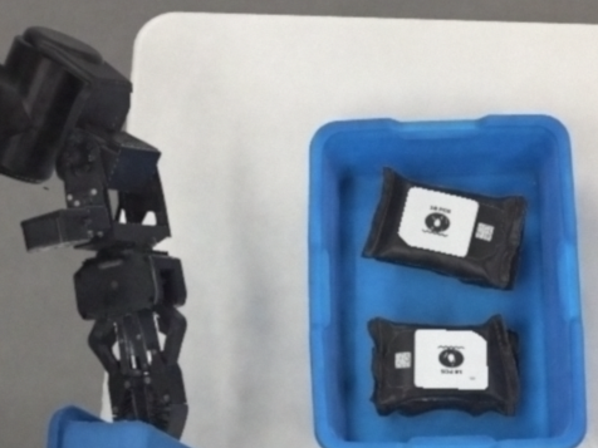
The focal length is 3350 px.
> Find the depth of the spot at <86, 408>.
Along the camera's viewing axis, the spot at <86, 408> is 382 centimeters out.
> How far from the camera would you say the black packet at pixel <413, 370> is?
From the look of it, the black packet at pixel <413, 370> is 296 centimeters from the camera.
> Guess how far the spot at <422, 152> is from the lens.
The camera sees the spot at <422, 152> at a depth of 307 centimeters.
